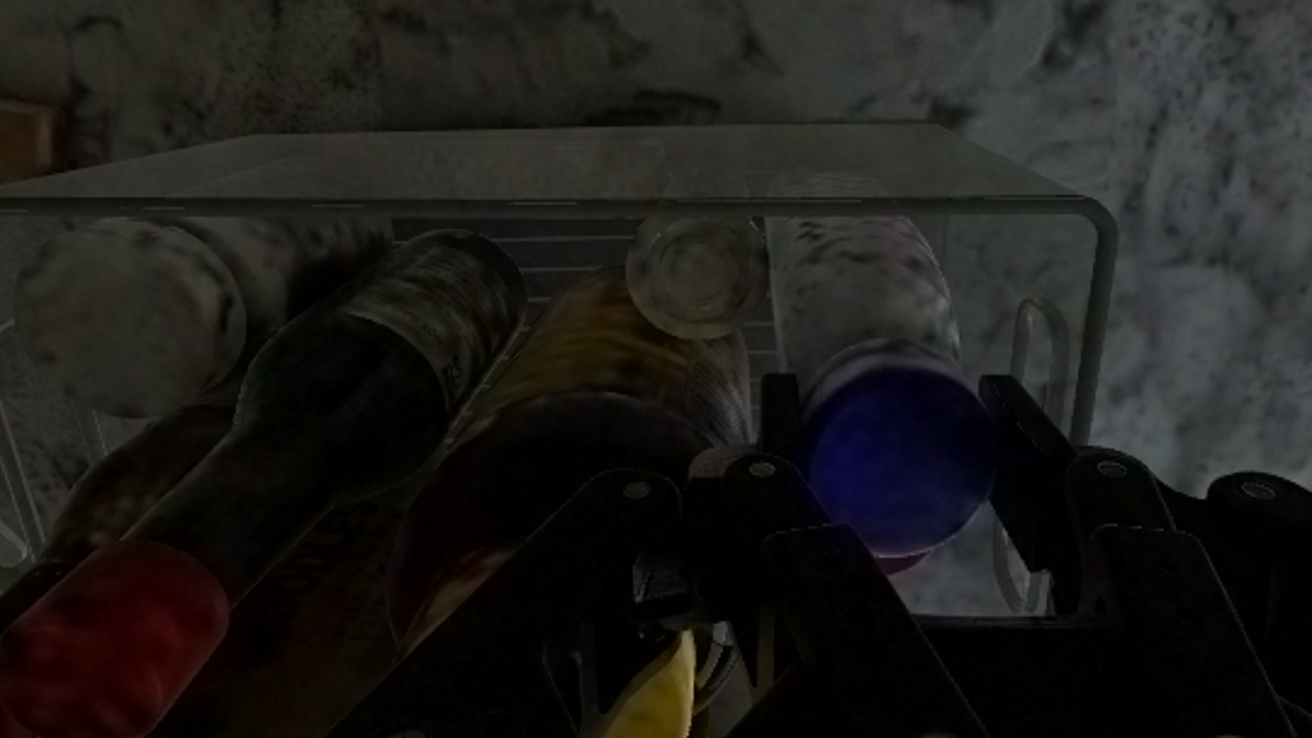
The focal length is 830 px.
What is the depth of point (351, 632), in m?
0.217
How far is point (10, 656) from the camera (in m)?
0.119
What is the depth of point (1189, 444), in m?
0.320
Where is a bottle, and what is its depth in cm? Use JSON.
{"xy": [332, 446], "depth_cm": 17.6}
